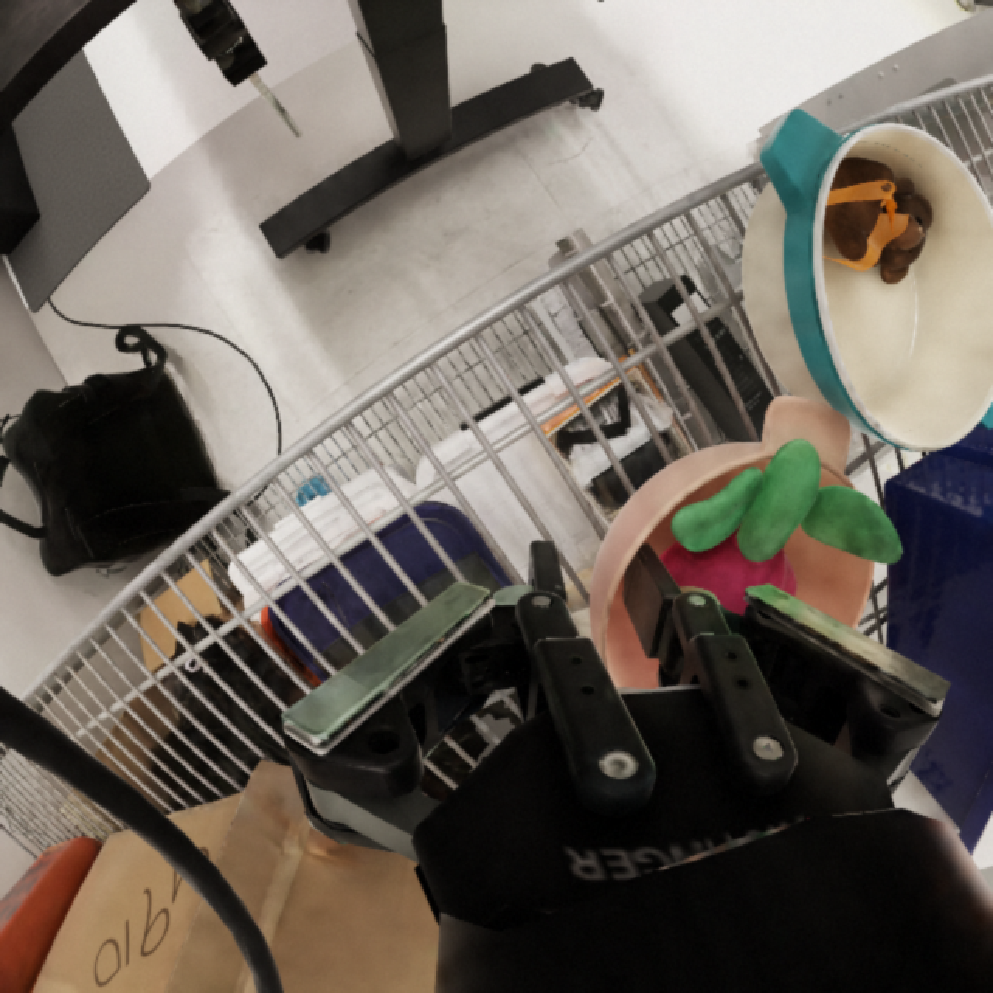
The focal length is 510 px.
<question>In the approach direction, what's the distance between the fingertips and the spot at pixel <978, 256>? I need it in cm.</question>
<answer>1.2 centimeters ahead.</answer>
<question>In the approach direction, what's the distance between the fingertips and the spot at pixel <872, 309>? I need it in cm.</question>
<answer>5.1 centimeters ahead.</answer>
<question>In the approach direction, what's the distance between the fingertips and the spot at pixel <947, 219>? I need it in cm.</question>
<answer>2.2 centimeters ahead.</answer>
<question>Relative to the gripper, how far over to the left or right is the spot at pixel <978, 256>? I need it in cm.</question>
<answer>18.1 centimeters right.</answer>
<question>What is the vertical displacement of the spot at pixel <978, 256> from the gripper axis in the gripper's frame? I need it in cm.</question>
<answer>About 13.4 centimeters up.</answer>
<question>How big a vertical shift, in the end effector's frame, aims the gripper at the spot at pixel <947, 219>? I need it in cm.</question>
<answer>About 14.9 centimeters up.</answer>
<question>Find the gripper-frame vertical offset from the pointing axis to the spot at pixel <872, 309>. I need it in cm.</question>
<answer>Just 10.1 centimeters up.</answer>
